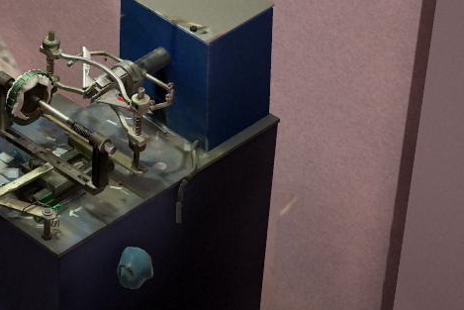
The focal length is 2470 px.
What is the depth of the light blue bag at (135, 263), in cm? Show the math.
Actual size ≈ 7.0 cm
Edge pixels: (135, 247), (135, 288)
Size in pixels = 288 − 247 = 41 px
Depth = focal length × actual size ÷ size in pixels = 2470 × 7.0 ÷ 41 = 421.7 cm
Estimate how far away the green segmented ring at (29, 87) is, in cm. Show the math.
Actual size ≈ 9.8 cm
Edge pixels: (13, 122), (43, 72)
Size in pixels = √((43 − 13)² + (122 − 72)²) = 58 px
Depth = focal length × actual size ÷ size in pixels = 2470 × 9.8 ÷ 58 = 417.3 cm
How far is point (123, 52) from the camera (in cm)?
436.4
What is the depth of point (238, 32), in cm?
423.2
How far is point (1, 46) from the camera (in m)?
5.307
